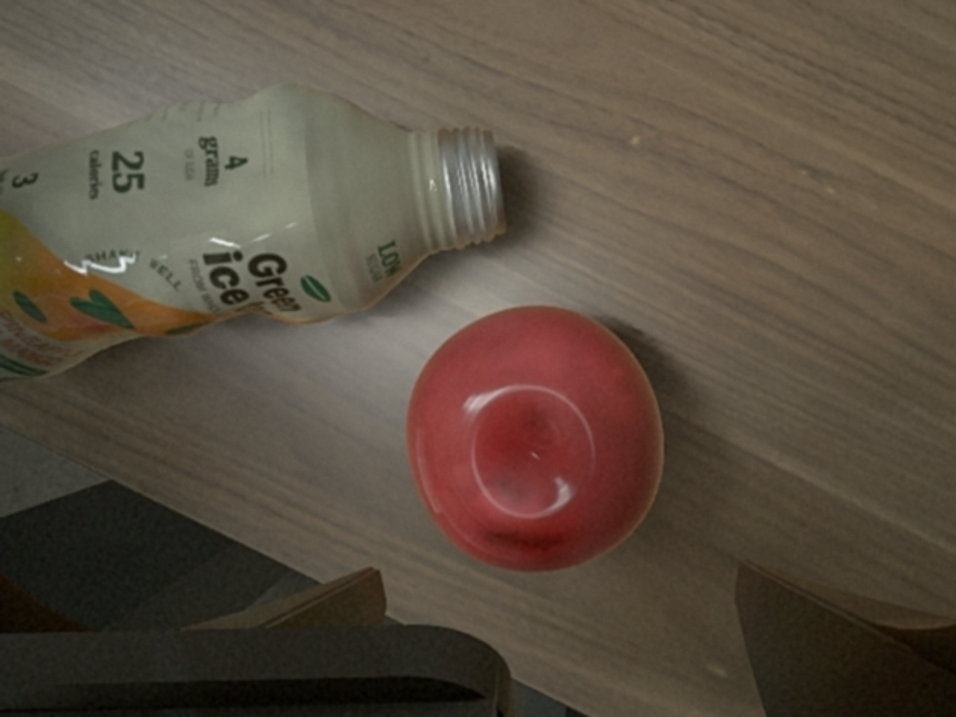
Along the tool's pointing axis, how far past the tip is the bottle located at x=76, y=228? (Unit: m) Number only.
0.080

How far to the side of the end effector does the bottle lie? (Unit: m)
left: 0.127

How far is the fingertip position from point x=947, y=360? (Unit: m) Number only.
0.173

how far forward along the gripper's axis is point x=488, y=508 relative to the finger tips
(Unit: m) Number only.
0.036

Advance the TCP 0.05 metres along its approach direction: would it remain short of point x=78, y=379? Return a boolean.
True

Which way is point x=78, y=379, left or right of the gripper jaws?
left

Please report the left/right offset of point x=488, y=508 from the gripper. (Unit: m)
left: 0.019

